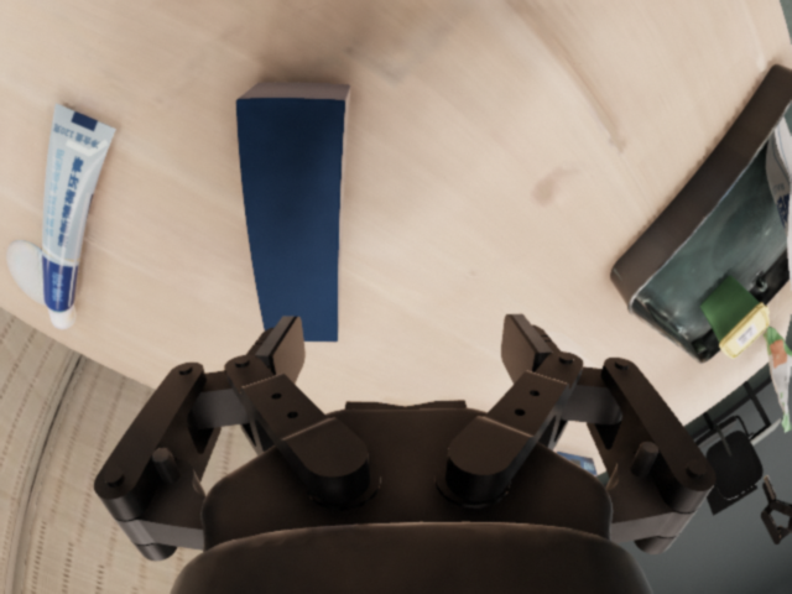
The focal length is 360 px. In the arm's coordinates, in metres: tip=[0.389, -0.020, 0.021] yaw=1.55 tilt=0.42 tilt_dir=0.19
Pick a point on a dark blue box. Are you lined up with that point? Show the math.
Dark blue box: at (305, 172)
Where the gripper would land: (386, 217)
Offset right in the image ≈ -0.040 m
Offset up in the image ≈ 0.049 m
Image right, in the arm's axes = (cos(yaw), sin(yaw)) = (cos(1.55), sin(1.55)) = (0.021, 1.000)
Image up, in the arm's axes = (-sin(yaw), cos(yaw)) = (-1.000, 0.021)
Move = offset right * image right + offset up * image up = -0.040 * (0.021, 1.000) + 0.049 * (-1.000, 0.021) = (-0.050, -0.039) m
Target = tip + move = (0.389, -0.020) + (-0.050, -0.039) = (0.339, -0.059) m
Distance to move = sqrt((-0.050)^2 + (-0.039)^2) = 0.063 m
Lined up (within 0.02 m)? 0.063 >= 0.02, so no
